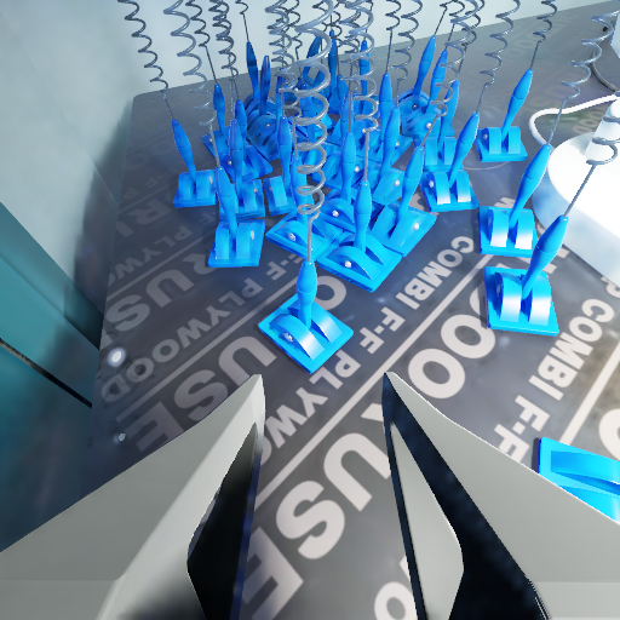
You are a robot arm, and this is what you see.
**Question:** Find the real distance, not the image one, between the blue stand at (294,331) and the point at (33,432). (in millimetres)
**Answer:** 365 millimetres

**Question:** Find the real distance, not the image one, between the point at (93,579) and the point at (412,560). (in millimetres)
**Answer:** 73 millimetres

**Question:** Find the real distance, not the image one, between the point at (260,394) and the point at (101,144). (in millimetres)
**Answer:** 536 millimetres

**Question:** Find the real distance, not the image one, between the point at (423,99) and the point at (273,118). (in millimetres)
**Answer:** 142 millimetres

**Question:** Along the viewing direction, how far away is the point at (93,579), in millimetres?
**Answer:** 41 millimetres

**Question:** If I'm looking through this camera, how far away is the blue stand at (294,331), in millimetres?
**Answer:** 195 millimetres

